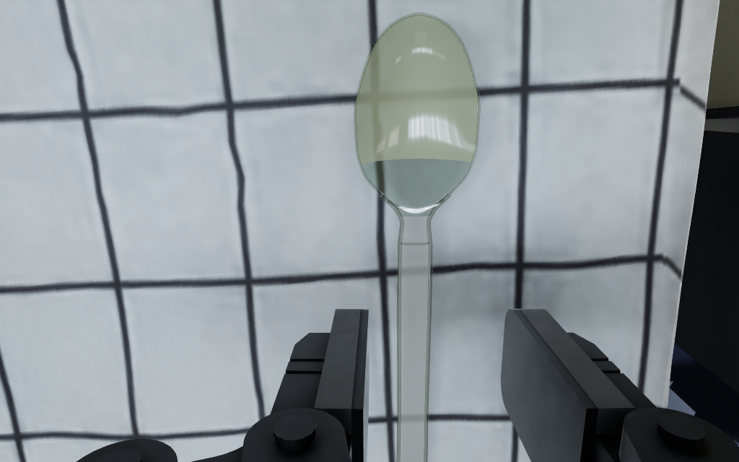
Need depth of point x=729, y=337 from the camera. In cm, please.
It's 28.2 cm away.
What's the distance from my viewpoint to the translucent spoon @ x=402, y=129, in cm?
12.7 cm or so.
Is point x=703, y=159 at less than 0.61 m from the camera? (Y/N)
Y
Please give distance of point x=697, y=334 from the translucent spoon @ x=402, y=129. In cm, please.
It comes to 28.3 cm.
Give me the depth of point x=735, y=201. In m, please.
Around 0.276 m.
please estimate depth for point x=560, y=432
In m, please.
About 0.075 m from the camera.
